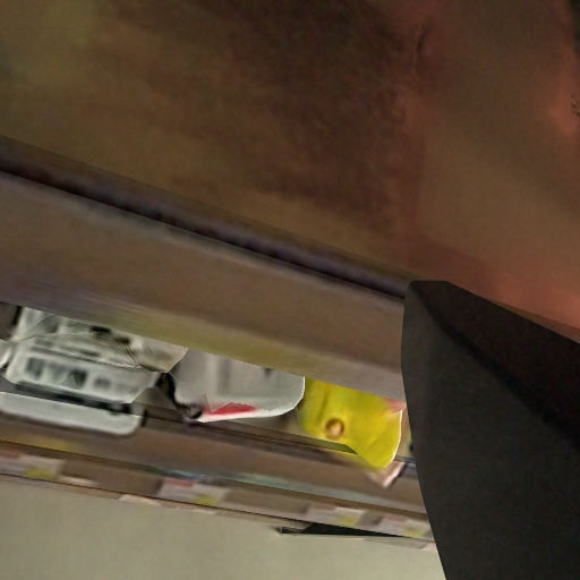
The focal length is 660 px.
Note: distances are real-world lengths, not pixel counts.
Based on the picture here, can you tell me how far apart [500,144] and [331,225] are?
82mm

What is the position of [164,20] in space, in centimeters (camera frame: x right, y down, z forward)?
(-3.5, -7.5, 18.4)

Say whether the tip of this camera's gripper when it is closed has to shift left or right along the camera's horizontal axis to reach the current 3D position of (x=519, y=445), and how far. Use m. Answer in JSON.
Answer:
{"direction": "right", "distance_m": 0.026}

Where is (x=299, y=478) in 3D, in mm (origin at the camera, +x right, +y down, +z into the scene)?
(7, 132, 462)

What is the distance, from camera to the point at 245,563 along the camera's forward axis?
121.2cm

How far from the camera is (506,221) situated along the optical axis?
22.0 cm

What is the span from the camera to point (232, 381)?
387 millimetres

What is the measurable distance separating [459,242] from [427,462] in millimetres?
156

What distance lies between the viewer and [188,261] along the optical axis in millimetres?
171

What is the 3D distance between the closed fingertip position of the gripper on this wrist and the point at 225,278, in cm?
10.4

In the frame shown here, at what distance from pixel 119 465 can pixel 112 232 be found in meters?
0.555

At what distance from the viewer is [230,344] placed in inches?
7.76

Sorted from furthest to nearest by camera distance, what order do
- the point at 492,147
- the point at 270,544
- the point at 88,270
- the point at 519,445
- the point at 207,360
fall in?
1. the point at 270,544
2. the point at 207,360
3. the point at 492,147
4. the point at 88,270
5. the point at 519,445

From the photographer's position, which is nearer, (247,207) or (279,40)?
(247,207)

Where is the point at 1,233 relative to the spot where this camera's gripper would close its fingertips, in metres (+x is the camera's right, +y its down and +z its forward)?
(-0.058, -0.018, 0.087)

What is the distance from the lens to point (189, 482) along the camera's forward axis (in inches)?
27.52

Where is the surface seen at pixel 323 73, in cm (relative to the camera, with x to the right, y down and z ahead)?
(1.0, -6.7, 20.4)

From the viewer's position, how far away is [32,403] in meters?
0.382

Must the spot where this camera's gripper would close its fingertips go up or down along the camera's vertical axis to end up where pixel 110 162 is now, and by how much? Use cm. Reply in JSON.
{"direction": "up", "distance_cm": 3.6}

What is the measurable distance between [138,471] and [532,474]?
2.234 feet

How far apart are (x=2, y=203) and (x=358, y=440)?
338mm

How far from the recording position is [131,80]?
0.173m

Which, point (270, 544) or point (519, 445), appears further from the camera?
point (270, 544)

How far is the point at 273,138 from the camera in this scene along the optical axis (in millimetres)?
188

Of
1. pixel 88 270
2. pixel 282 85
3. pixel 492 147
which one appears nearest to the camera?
pixel 88 270

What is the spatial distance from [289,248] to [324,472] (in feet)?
1.057

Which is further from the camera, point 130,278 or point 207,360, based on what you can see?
point 207,360
